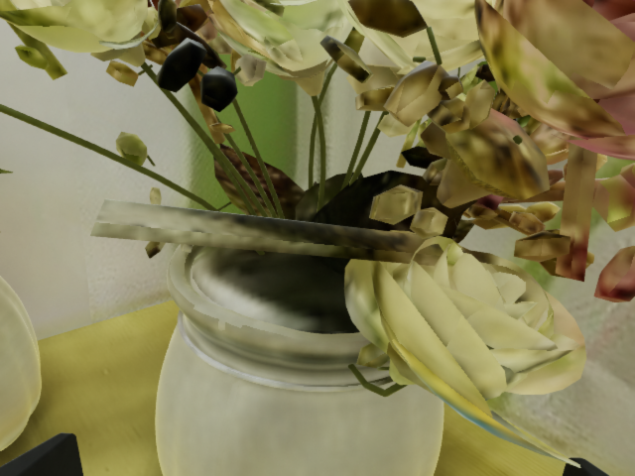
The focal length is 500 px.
Which is nearest the camera out of point (275, 439) and point (451, 297)? -> Looks like point (451, 297).
How far do you reckon point (304, 296) is from point (396, 431)? I need it in millimetres. -> roughly 43 mm
the depth at point (330, 469)? I need it in millimetres. -> That's 123 mm.
How far does point (396, 431) lie from the point of view of this shot? I need it in millimetres. -> About 128 mm from the camera.
For this photo, is point (580, 366) or point (248, 255) closer to the camera? -> Point (580, 366) is closer.
Depth of point (304, 296) from the viewer? I need it in millimetres. -> The camera is 125 mm from point (304, 296).
How far is point (451, 297) from point (248, 255)? I need it in millimetres. -> Around 74 mm.
